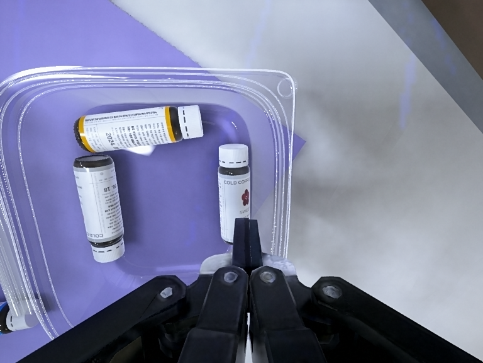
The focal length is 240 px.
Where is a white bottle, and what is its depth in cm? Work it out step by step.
Location: (240, 205)
Edge pixels: (219, 205), (250, 204)
Size in the image = √((250 − 219)² + (205 − 204)²) = 31 px
True size ≈ 2.4 cm
Distance = focal length × true size / size in the image = 240 × 2.4 / 31 = 18.6 cm
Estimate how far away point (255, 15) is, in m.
0.16
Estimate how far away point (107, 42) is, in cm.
15.4
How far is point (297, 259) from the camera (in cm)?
23.5
